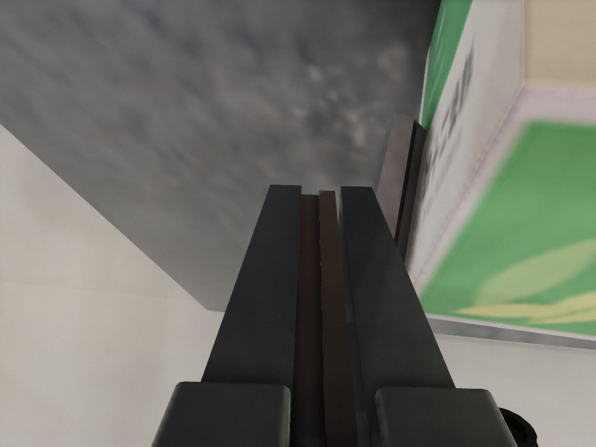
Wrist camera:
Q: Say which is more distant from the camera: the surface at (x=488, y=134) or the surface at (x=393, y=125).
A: The surface at (x=393, y=125)
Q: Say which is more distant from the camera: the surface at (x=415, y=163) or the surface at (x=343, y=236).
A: The surface at (x=415, y=163)
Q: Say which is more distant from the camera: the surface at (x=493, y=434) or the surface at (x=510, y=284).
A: The surface at (x=510, y=284)
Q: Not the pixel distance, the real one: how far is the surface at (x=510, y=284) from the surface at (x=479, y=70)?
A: 1.7 in
